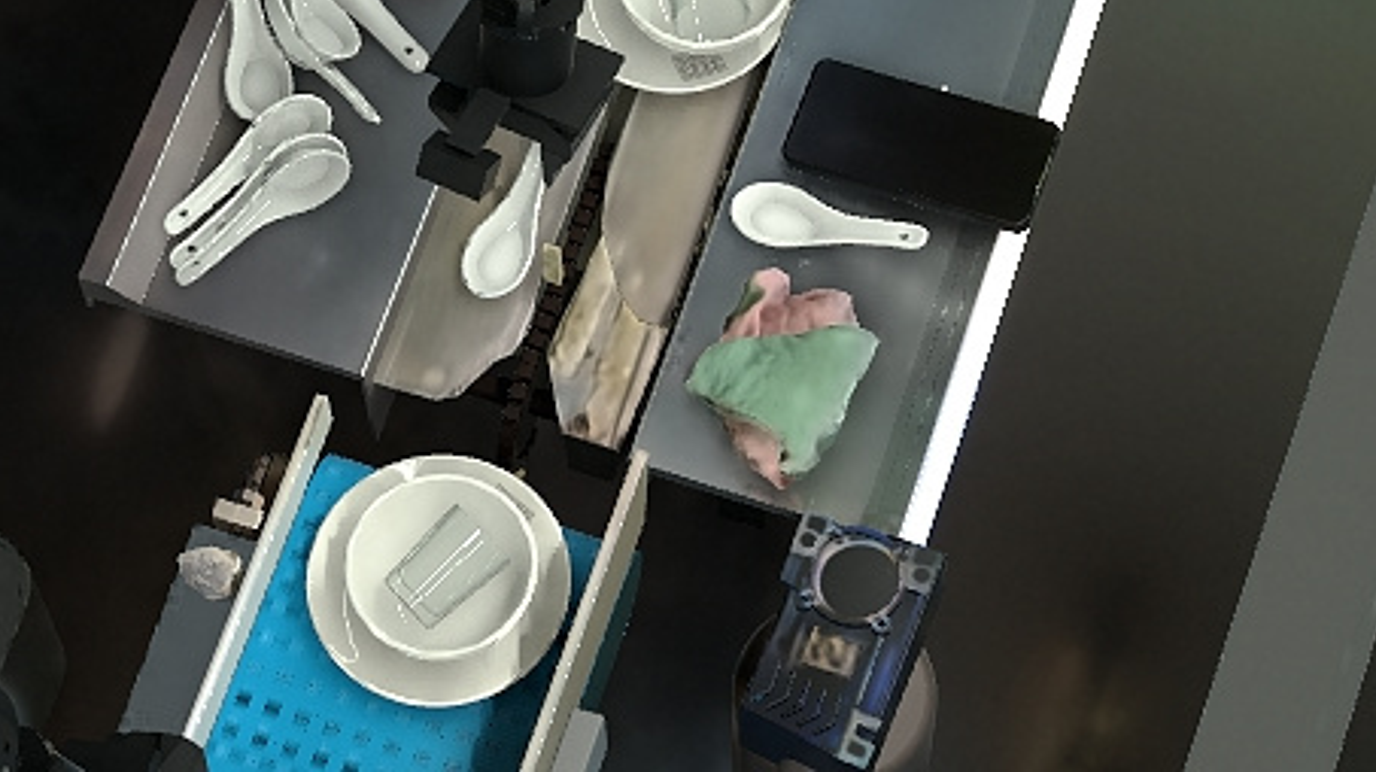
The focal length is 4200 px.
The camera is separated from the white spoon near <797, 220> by 2.62m.
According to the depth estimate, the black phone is 2.61m from the camera.
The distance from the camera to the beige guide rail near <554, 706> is 2.36m.
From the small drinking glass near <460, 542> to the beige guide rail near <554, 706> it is 0.14m.
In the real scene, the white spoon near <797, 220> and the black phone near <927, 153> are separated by 0.09m, point to point.
